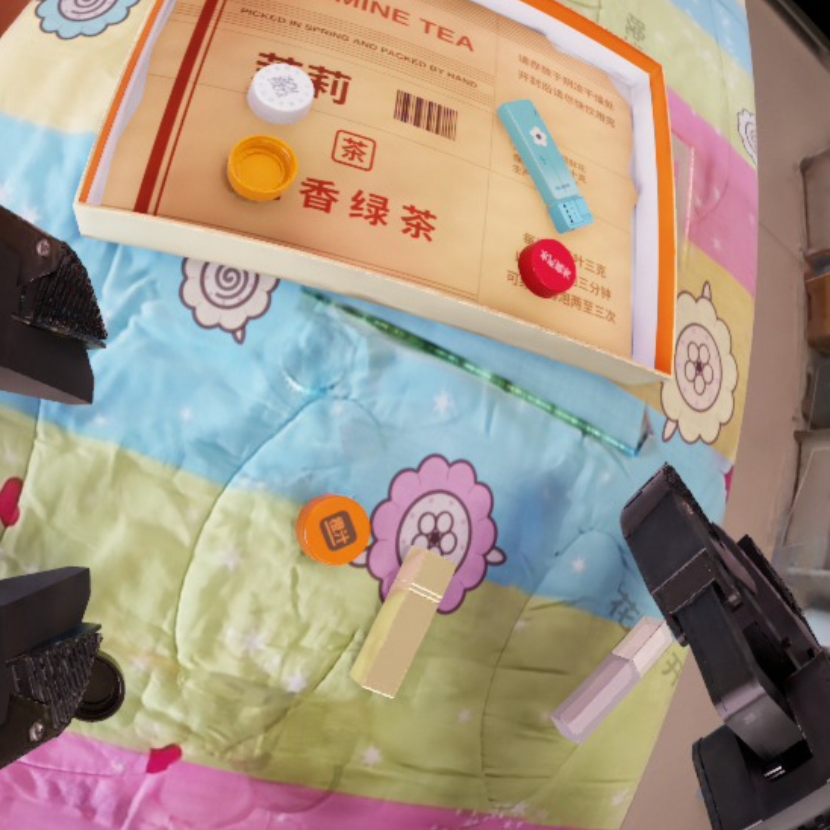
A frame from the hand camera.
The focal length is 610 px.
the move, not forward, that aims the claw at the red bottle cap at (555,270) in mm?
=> 190mm to the right, then 111mm up
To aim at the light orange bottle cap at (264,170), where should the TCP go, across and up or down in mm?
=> 47mm to the right, then 145mm up
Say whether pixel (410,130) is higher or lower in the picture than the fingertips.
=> higher
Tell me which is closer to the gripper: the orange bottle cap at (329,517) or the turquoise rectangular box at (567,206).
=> the orange bottle cap
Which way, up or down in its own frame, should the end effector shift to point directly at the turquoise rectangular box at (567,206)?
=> up
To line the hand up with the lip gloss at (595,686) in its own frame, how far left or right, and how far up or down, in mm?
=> 220mm to the right, then 111mm down
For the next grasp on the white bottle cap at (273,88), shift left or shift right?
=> right
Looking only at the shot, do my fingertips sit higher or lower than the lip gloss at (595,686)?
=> higher
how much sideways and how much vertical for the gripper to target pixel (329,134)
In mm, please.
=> 76mm to the right, then 172mm up
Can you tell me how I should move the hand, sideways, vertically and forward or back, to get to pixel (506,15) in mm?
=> 186mm to the right, then 299mm up, then 115mm forward
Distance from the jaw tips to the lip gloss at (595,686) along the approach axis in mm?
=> approximately 123mm
